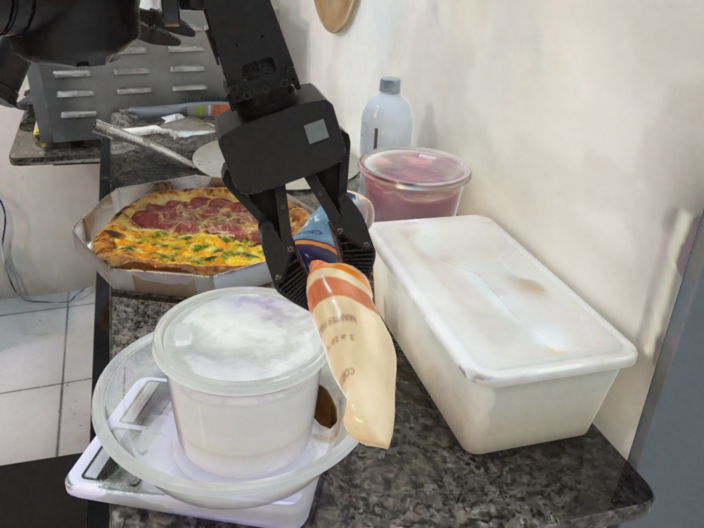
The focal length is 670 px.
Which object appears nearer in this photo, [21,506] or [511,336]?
[511,336]

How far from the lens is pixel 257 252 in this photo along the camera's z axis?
3.277 ft

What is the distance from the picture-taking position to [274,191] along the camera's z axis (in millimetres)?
483

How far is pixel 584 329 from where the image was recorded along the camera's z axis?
0.68 m

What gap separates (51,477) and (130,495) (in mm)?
911

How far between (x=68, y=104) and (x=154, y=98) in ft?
0.65

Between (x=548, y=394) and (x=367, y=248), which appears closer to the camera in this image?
(x=367, y=248)

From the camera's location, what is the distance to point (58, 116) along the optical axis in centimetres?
160.5

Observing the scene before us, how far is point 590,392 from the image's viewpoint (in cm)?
66.4

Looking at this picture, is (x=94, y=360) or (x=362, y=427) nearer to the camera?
(x=362, y=427)

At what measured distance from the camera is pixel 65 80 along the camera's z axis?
1573 mm

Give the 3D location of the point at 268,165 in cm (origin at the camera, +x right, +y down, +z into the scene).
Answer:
(-5.6, -6.6, 45.1)

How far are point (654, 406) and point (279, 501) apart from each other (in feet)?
1.21

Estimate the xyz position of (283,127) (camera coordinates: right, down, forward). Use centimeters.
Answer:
(-4.5, -8.9, 44.2)

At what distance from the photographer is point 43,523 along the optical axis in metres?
1.26

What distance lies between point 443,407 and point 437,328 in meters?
0.10

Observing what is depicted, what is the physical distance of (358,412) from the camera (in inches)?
15.46
